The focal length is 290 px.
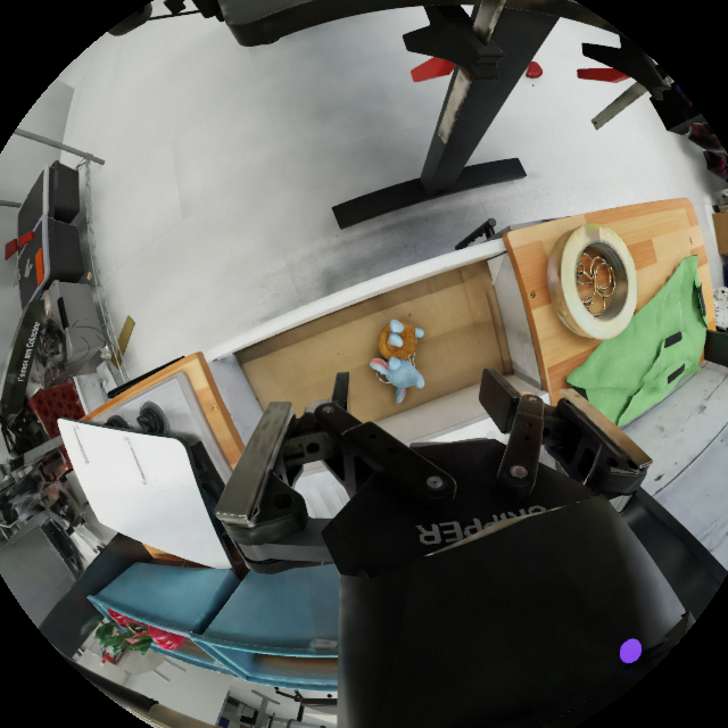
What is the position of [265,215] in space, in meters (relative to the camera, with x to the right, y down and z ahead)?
(-0.301, -0.454, 0.771)

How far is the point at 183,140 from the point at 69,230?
0.575 metres

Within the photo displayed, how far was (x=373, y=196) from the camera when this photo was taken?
0.708 m

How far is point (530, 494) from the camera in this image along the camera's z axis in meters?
0.068

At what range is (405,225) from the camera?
758 mm

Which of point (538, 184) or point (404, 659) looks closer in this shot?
point (404, 659)

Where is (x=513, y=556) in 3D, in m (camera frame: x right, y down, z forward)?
(0.022, 0.028, 0.031)

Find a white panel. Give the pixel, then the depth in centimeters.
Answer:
(141, 484), 25.6 centimeters

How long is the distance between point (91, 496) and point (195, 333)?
669mm

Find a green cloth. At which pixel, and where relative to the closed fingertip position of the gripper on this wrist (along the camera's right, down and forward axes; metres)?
(672, 333), offset (0.370, -0.046, 0.050)

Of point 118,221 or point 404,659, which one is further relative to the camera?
point 118,221

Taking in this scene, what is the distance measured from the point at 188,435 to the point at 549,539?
327 millimetres

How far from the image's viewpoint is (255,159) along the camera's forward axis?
28.82 inches

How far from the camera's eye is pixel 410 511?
68mm

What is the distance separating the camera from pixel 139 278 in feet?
2.722

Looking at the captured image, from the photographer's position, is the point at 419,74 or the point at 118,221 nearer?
the point at 419,74

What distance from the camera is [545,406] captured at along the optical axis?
11.8 cm

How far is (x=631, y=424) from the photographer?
23.6cm

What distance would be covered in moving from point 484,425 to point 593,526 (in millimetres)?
245
